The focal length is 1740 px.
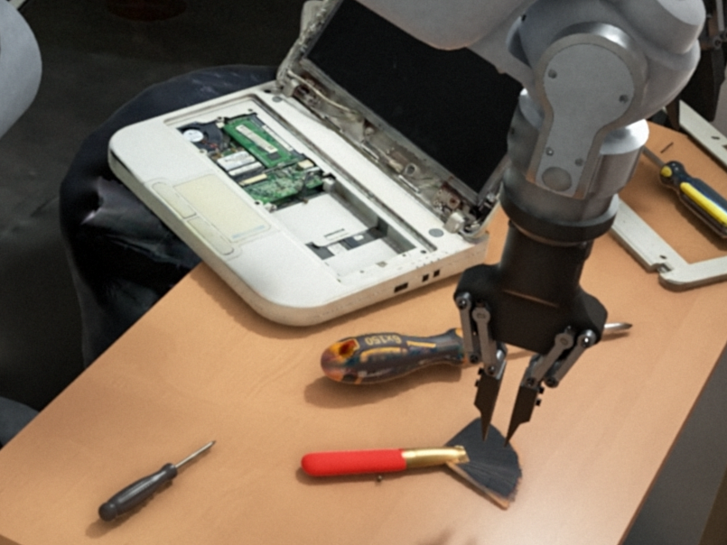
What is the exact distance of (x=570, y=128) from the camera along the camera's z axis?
0.914 meters

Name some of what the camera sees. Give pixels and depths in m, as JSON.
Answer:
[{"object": "red-handled black brush", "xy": [501, 476], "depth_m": 1.160}, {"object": "small black screwdriver", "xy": [130, 502], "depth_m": 1.083}]

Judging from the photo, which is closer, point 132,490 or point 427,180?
point 132,490

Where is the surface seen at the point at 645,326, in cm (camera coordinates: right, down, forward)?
(21.6, 4.1, 133.0)

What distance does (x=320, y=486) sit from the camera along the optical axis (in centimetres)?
113.5

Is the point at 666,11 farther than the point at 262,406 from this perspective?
No

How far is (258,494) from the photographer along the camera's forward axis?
44.16 inches

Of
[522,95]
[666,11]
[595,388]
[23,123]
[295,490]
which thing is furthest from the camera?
[23,123]

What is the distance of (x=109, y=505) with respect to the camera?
1.073 meters

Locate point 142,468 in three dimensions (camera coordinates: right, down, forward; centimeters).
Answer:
(-14.3, 12.7, 112.5)

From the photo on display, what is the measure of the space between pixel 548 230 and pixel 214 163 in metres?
0.483

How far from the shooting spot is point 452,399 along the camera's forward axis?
1227 millimetres

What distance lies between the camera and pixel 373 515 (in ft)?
3.678

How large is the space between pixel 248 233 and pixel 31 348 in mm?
1198

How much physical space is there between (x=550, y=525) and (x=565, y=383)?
150 mm

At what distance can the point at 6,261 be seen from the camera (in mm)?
2594

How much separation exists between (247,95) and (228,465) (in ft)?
1.405

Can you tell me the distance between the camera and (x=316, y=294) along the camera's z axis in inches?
49.78
